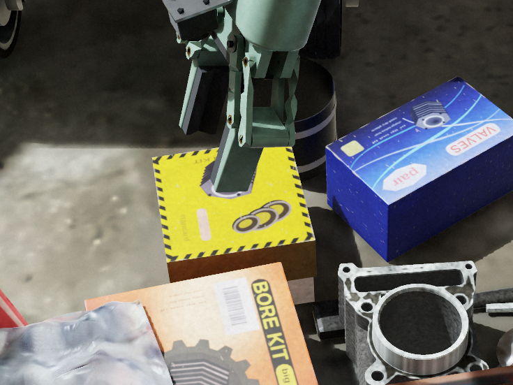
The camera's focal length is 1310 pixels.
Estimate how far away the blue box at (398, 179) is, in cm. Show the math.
True size ≈ 17.3 cm
Opposite edges: (338, 215), (509, 116)
Size in pixels = √((509 − 338)² + (215 − 116)²) = 198 px
Distance from the camera = focal length × true size ÷ size in pixels = 1310 × 17.3 ÷ 198 = 114.5 cm
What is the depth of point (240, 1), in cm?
75.1
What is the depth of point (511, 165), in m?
1.156
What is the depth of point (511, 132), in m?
1.131
